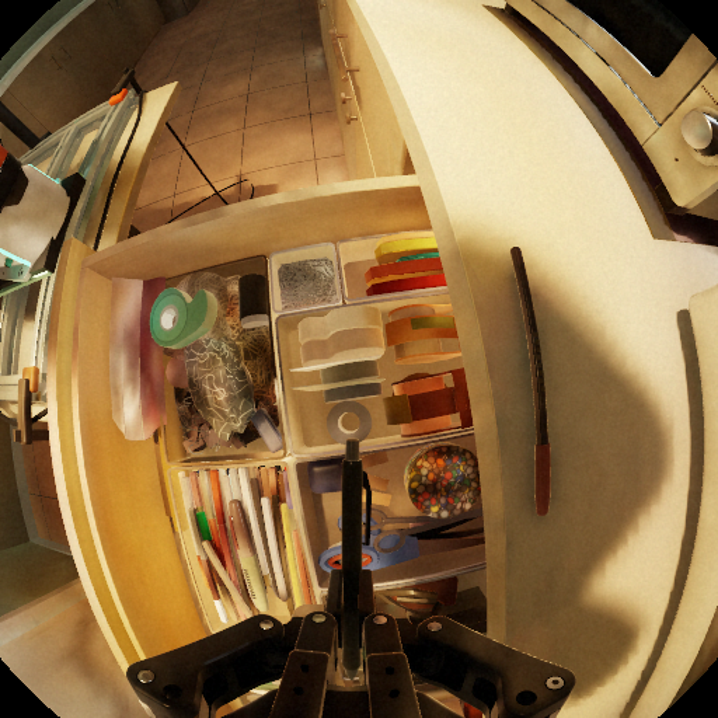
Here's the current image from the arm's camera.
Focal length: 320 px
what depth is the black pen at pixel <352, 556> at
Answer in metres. ~0.125 m.
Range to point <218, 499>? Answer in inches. ~11.9 in.
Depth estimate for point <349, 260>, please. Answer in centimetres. ~38.4 cm.
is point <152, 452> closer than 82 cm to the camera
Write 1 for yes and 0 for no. 1
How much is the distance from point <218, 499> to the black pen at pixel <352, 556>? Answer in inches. ~9.5 in.
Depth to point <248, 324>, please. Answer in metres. ~0.332 m.
